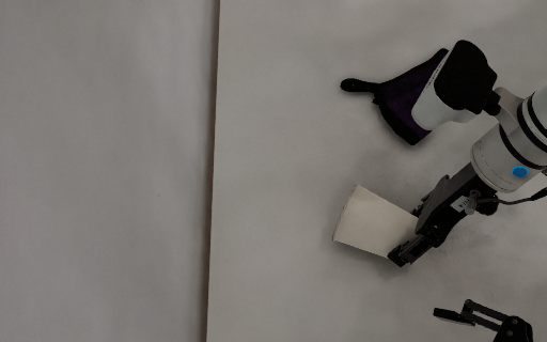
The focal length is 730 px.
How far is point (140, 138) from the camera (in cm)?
65.8
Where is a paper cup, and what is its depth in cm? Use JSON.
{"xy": [396, 226], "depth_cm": 75.8}
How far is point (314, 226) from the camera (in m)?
0.833
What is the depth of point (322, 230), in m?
0.830
